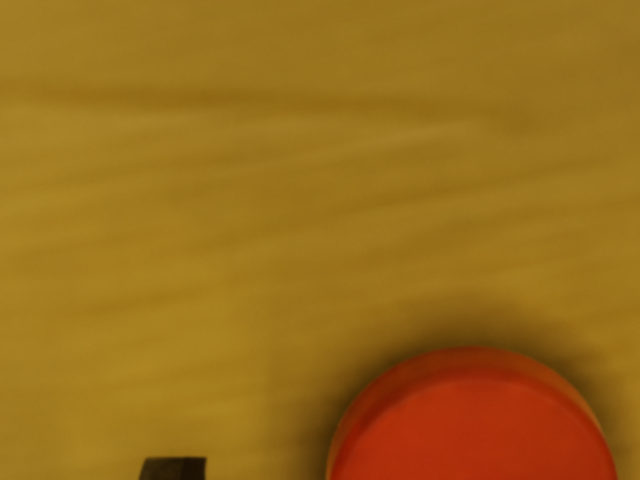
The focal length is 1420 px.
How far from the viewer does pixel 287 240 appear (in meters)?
0.181

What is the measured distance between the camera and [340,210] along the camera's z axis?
0.180 m

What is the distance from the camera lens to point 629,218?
0.182m

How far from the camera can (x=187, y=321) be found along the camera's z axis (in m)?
0.183

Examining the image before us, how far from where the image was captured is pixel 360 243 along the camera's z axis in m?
0.181

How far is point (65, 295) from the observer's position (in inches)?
7.12

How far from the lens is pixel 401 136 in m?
0.178
